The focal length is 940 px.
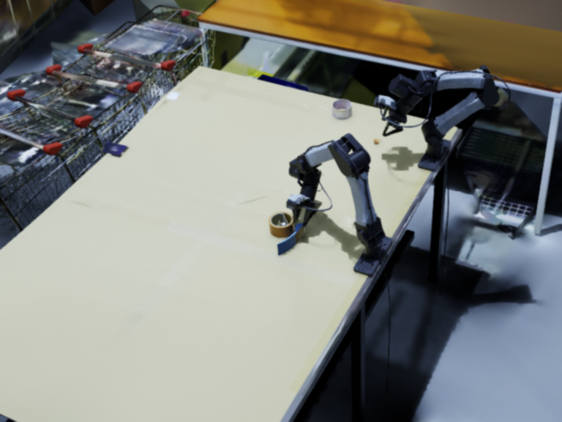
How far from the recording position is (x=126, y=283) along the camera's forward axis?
10.747 feet

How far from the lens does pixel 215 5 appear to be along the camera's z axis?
4743mm

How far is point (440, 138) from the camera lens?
3.613 m

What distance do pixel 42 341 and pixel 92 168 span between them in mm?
906

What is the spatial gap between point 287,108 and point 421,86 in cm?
74.7

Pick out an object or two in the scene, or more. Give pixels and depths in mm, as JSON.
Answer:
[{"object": "pale hollow cylinder", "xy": [336, 106], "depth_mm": 3965}, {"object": "shopping trolley", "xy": [53, 149], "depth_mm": 3823}, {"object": "blue curved panel", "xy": [298, 231], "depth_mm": 3355}]

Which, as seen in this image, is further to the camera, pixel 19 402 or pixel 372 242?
pixel 372 242

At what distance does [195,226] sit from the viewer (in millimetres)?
3476

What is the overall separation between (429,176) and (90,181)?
132.8 centimetres

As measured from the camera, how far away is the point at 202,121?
3.975m

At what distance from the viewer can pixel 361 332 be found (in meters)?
3.428

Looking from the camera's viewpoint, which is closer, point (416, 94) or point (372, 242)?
point (372, 242)

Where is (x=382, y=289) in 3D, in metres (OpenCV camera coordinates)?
(0.435, 0.337, 4.028)

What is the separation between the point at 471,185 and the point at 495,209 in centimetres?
23.3

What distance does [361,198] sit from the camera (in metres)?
3.142

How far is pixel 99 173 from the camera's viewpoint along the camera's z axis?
147.61 inches

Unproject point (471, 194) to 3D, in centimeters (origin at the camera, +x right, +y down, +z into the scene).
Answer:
(97.7, -8.4, 481.4)

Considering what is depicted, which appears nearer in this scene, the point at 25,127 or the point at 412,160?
the point at 412,160
